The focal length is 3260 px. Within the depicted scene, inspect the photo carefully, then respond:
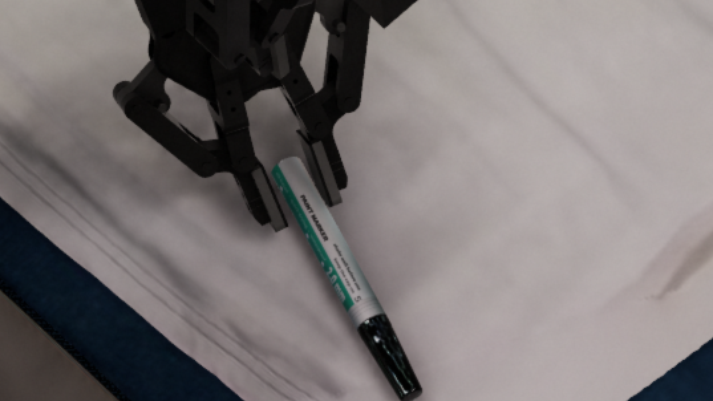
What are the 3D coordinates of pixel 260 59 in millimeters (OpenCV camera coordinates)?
(-39, -57, 1315)

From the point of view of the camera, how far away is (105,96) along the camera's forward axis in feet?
5.454

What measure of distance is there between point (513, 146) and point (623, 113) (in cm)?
5.8

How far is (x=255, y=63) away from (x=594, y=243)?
344 millimetres

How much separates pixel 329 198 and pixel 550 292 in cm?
11.8

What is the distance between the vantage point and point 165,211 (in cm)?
163.3

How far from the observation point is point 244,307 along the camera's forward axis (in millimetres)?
1609

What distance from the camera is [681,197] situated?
1.621 metres

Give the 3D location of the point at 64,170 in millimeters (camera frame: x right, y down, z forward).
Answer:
(-147, -15, 1646)

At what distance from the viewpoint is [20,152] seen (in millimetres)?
1655

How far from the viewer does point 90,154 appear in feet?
5.410

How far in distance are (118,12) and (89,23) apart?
1.6cm

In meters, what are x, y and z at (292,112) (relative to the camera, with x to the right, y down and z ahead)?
(-0.031, -0.044, 1.608)

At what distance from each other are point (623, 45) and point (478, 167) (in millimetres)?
100

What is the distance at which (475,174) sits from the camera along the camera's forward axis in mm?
1633

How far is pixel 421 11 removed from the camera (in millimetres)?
1672

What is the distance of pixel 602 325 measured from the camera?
5.237 feet

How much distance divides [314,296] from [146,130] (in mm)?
123
